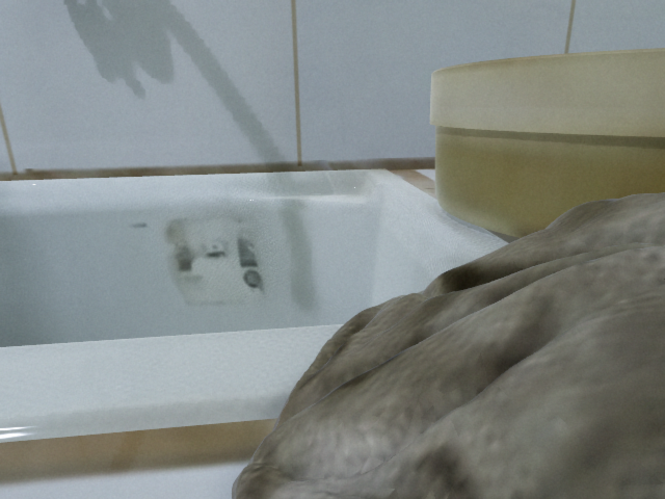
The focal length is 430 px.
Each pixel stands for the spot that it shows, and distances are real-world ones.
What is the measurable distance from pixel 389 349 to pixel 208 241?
33.2 cm

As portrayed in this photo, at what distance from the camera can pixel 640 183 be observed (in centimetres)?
14.4

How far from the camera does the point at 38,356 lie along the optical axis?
10.3 centimetres

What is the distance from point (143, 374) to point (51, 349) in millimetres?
29

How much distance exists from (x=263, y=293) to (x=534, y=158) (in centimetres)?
27.3

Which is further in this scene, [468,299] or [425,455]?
[468,299]

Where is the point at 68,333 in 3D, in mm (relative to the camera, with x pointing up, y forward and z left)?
(-75, 389, 238)

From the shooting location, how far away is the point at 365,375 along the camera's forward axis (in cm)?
6.2

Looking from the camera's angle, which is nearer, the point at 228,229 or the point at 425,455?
the point at 425,455

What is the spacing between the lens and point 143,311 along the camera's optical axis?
0.396 meters

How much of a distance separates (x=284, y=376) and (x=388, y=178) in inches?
10.57

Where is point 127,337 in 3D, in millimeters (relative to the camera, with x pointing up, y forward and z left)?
(-81, 400, 190)

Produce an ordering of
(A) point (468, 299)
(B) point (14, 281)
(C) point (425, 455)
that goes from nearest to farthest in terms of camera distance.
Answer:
(C) point (425, 455), (A) point (468, 299), (B) point (14, 281)

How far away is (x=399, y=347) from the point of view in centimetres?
6.9

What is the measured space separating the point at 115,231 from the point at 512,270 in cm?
37.1

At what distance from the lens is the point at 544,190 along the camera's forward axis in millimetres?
162

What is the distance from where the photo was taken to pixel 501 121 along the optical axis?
0.166 m

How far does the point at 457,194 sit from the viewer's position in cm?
20.2

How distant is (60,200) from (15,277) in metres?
0.077

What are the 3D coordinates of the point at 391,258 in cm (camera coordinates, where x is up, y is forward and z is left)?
(-0.6, 28.9, -3.9)

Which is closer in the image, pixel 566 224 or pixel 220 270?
pixel 566 224

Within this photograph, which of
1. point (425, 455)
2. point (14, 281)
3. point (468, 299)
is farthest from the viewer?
point (14, 281)

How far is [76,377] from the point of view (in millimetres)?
94
